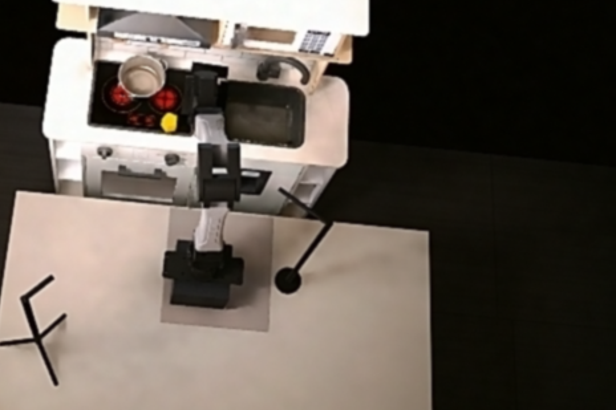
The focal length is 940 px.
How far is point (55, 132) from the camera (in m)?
2.44
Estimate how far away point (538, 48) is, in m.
3.31
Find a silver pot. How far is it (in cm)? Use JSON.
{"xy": [148, 73], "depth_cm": 251.5}
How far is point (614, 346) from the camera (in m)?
2.96
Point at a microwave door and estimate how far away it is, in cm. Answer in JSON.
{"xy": [268, 36], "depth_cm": 223.5}
